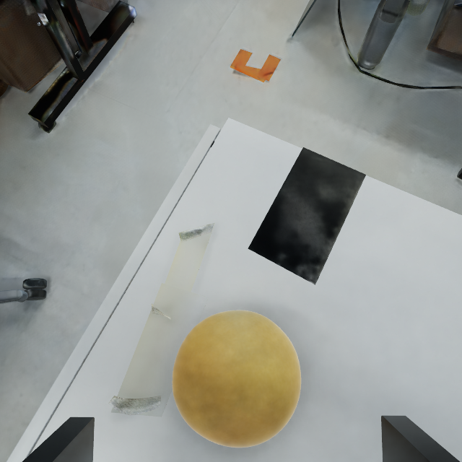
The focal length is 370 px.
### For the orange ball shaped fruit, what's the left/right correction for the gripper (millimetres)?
Left: 1 mm.

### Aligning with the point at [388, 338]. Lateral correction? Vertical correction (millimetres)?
Right: 94 mm, up: 13 mm.

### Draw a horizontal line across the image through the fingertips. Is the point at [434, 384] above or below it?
Above.

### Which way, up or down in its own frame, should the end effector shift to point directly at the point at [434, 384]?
Down.

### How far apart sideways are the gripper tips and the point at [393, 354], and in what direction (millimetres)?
Right: 95 mm.

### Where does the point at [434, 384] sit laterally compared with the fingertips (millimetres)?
Right: 117 mm.

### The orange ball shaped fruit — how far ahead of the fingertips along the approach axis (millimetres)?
32 mm.

